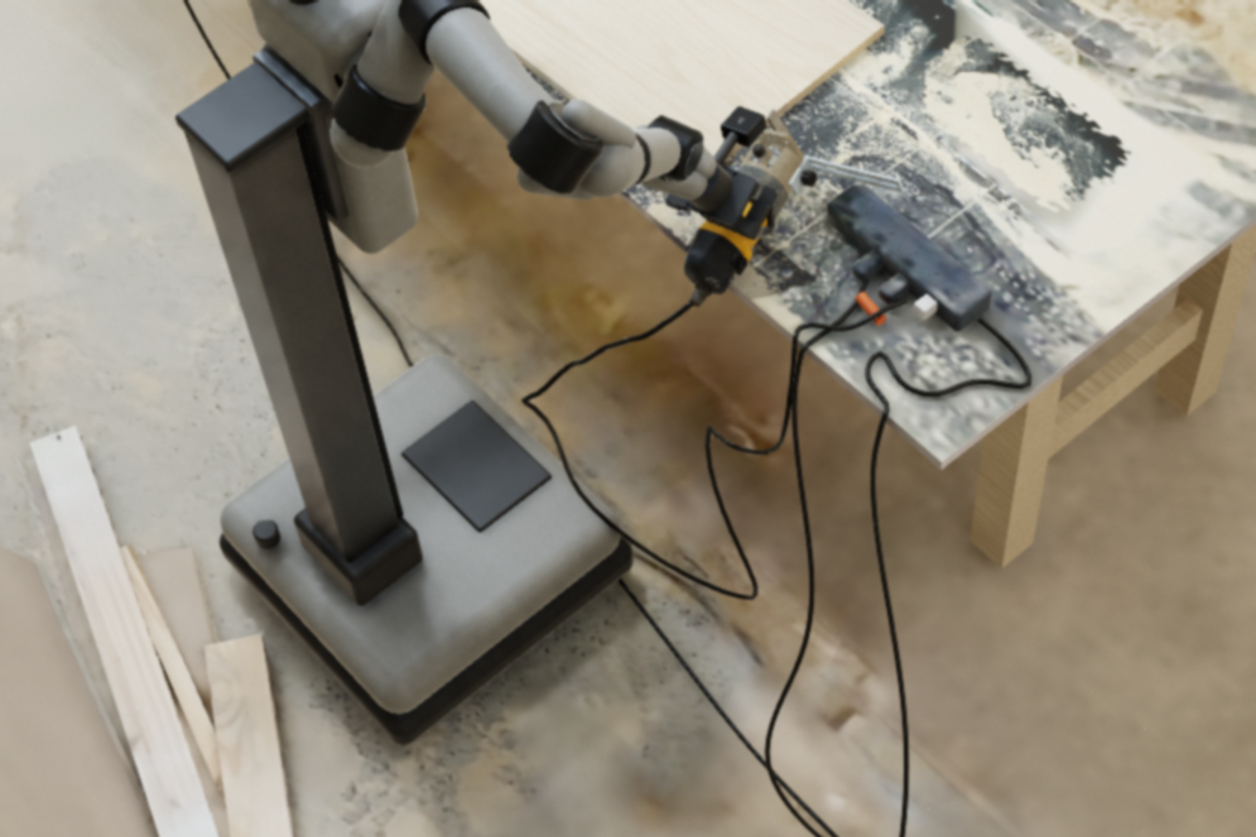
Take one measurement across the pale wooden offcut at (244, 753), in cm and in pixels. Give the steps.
Physical size ≈ 9.8 cm
Endpoints: (219, 757), (281, 748)
Apparent size = √((281 - 219)² + (757 - 748)²) = 63 px
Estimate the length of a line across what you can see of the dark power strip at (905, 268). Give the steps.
Physical size ≈ 24.3 cm
Endpoints: (827, 203), (971, 323)
Apparent size = √((971 - 827)² + (323 - 203)²) = 187 px
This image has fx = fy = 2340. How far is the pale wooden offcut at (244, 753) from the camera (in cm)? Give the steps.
Distance = focal length · physical size / apparent size = 2340 · 9.8 / 63 = 364.0 cm
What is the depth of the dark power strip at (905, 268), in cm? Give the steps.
Distance = focal length · physical size / apparent size = 2340 · 24.3 / 187 = 304.1 cm
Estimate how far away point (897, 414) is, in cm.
284.0
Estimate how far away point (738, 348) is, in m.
4.00
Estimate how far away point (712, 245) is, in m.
2.92
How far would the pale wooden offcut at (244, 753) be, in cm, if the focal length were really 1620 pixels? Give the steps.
Distance = focal length · physical size / apparent size = 1620 · 9.8 / 63 = 252.0 cm
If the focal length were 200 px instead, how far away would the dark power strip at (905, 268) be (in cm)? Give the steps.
Distance = focal length · physical size / apparent size = 200 · 24.3 / 187 = 26.0 cm
